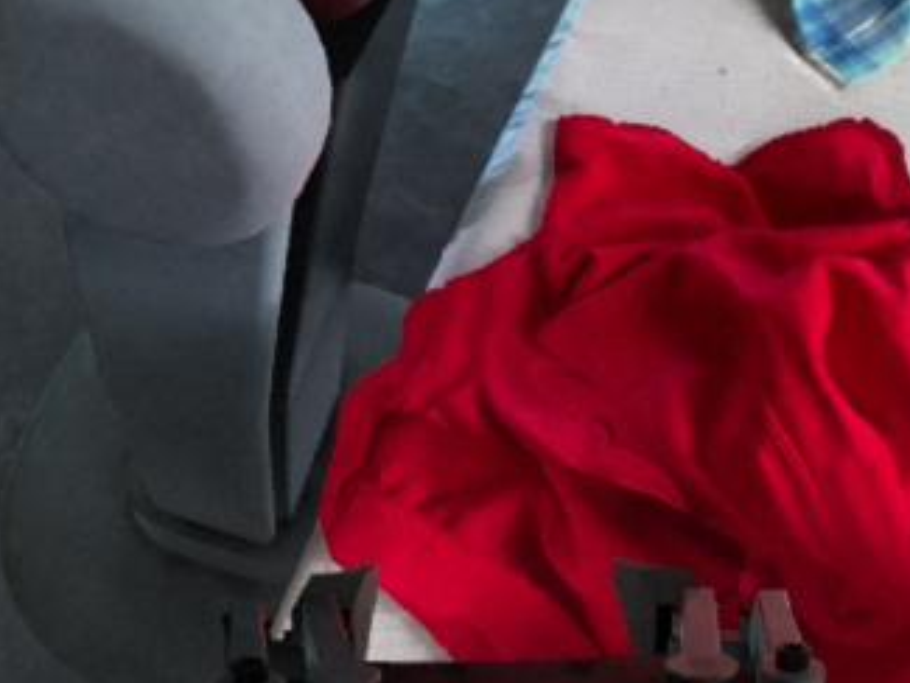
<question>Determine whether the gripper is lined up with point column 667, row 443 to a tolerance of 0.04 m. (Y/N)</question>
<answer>N.</answer>
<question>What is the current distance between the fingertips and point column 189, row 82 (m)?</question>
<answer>0.166 m.</answer>
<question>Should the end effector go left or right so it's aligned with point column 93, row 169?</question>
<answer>Left.</answer>
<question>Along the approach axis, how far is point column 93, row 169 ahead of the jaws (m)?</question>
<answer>0.068 m.</answer>
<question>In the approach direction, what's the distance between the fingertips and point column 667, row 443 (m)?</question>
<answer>0.103 m.</answer>
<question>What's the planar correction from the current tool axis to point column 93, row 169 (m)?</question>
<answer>0.143 m left / 0.119 m up.</answer>
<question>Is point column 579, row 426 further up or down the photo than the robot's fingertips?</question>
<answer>Up.</answer>
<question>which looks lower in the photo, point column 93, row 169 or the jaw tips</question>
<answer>The jaw tips.</answer>
